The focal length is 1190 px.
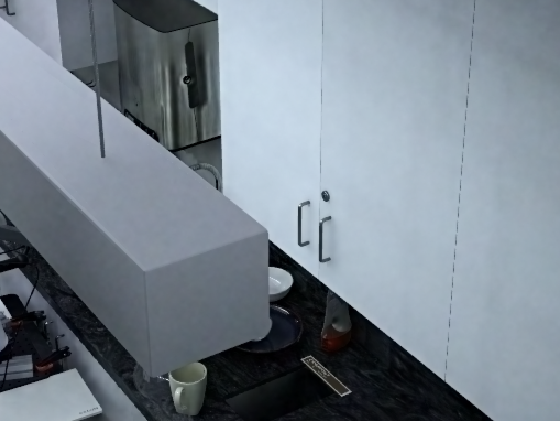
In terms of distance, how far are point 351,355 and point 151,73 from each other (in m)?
0.983

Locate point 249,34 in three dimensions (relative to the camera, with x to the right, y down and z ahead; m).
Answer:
(-0.068, -0.384, 2.596)

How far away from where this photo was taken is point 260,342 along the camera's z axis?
318.4 cm

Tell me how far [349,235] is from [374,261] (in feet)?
0.295

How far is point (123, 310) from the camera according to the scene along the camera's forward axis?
1.021 m

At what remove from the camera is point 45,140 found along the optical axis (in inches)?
45.65

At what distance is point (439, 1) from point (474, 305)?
0.559 m

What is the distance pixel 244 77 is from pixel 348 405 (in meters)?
0.878

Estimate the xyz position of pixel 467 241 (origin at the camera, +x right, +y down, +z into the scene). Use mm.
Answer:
(336, 56, 2139)

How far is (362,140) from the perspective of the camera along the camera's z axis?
233.4cm

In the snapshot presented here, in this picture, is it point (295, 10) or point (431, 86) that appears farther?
point (295, 10)

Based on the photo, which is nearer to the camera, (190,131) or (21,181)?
(21,181)

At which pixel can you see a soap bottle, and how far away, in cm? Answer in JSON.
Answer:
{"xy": [341, 326], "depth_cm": 314.5}

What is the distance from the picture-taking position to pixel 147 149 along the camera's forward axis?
3.749 feet

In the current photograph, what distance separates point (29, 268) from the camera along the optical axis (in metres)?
3.526

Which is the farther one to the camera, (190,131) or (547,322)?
(190,131)

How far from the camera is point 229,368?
310.8 cm

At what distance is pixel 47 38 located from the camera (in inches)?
144.39
